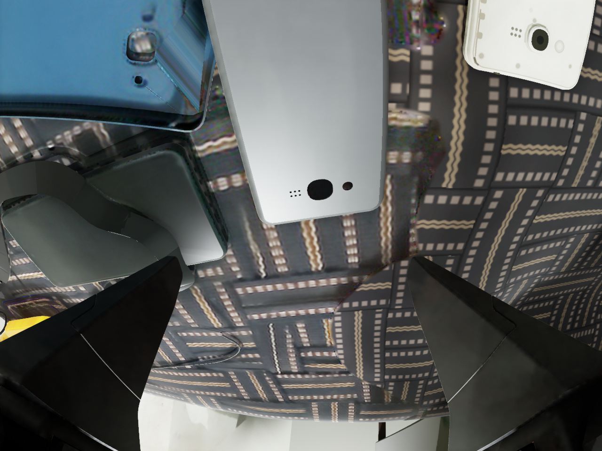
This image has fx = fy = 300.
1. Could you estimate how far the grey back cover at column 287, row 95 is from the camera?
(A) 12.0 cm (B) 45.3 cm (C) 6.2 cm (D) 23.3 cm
(A) 12.0 cm
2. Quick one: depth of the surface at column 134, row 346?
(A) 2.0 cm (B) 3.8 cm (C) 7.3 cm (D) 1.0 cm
(C) 7.3 cm
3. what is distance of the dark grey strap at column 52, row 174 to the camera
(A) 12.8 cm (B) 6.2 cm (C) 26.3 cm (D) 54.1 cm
(A) 12.8 cm
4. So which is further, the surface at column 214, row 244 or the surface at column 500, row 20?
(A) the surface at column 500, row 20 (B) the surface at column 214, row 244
(B) the surface at column 214, row 244
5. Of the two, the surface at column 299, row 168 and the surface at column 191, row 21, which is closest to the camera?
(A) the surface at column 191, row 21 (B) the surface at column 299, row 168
(A) the surface at column 191, row 21
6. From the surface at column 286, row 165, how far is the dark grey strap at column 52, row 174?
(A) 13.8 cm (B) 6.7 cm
(A) 13.8 cm
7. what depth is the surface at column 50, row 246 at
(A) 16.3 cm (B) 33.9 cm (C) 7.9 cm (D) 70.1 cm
(A) 16.3 cm
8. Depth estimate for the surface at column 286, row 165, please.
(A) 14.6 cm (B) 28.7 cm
(A) 14.6 cm
